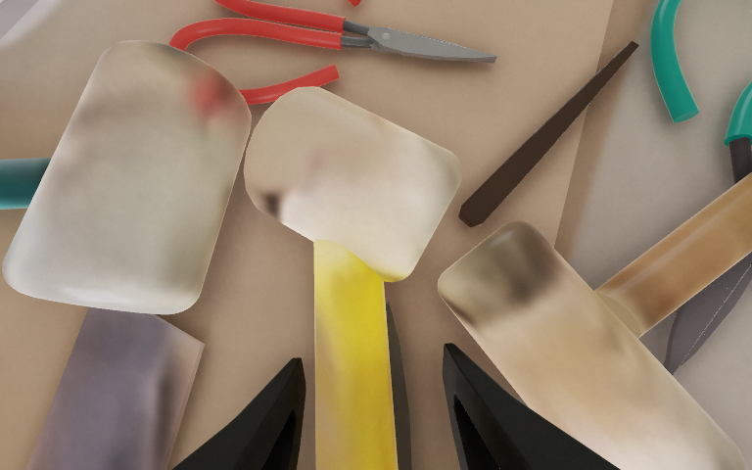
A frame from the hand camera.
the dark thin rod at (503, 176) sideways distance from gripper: 2.1 inches right
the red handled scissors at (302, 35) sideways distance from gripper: 1.2 inches left
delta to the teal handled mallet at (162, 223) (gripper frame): 2.4 inches left, 1.9 inches up, 0.3 inches forward
